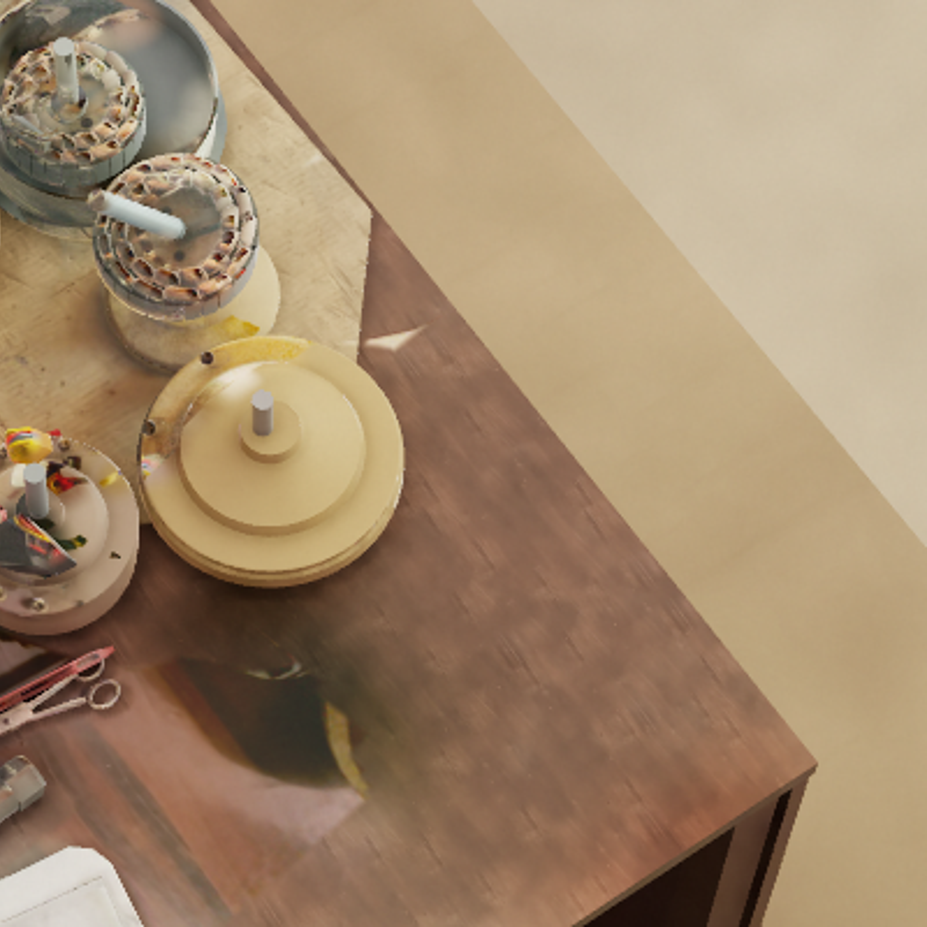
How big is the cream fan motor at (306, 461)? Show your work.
Actual size ~ 19.8 cm
Endpoints: (137, 461), (402, 461)
Size in pixels = 402 - 137 = 265 px
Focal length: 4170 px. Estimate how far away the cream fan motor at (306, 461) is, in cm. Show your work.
Distance from the camera = focal length * actual size / size in pixels = 4170 * 19.8 / 265 = 311.6 cm
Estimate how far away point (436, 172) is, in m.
4.137
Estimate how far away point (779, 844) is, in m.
3.173
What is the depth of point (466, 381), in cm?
318.4
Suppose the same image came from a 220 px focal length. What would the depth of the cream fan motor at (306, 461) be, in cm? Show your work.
Distance from the camera = focal length * actual size / size in pixels = 220 * 19.8 / 265 = 16.4 cm
